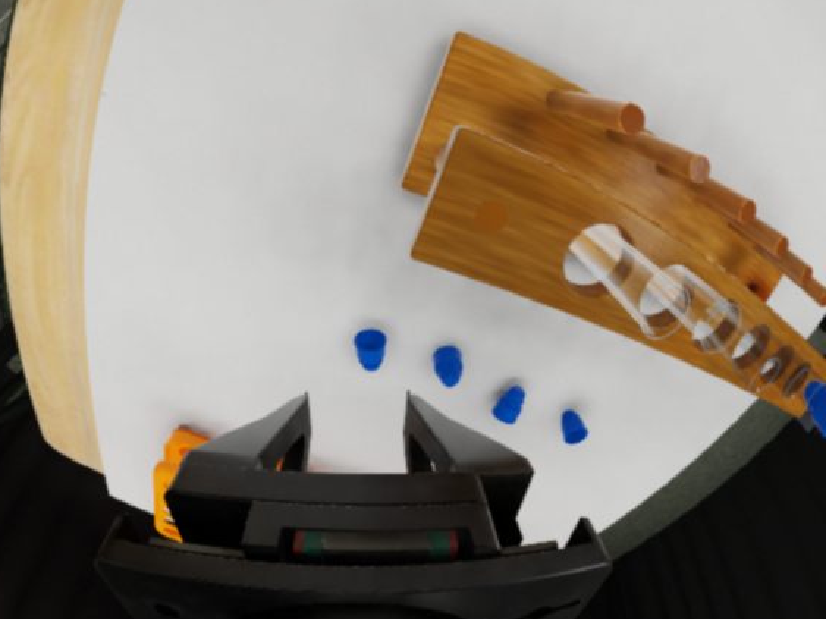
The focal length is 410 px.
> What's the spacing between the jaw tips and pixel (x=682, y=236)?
Estimated at 17.7 cm.
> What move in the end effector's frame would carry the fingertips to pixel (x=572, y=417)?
Using the gripper's own axes, the move from the fingertips to pixel (x=572, y=417) is 13.5 cm right, 4.6 cm down and 5.0 cm forward.
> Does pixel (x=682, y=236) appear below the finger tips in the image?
No.
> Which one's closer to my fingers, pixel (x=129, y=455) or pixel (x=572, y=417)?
Pixel (x=572, y=417) is closer.
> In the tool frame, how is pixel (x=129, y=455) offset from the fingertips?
Shift 20.1 cm left, 13.1 cm down and 10.5 cm forward.
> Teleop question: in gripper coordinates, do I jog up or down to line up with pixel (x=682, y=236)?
You'd move up.
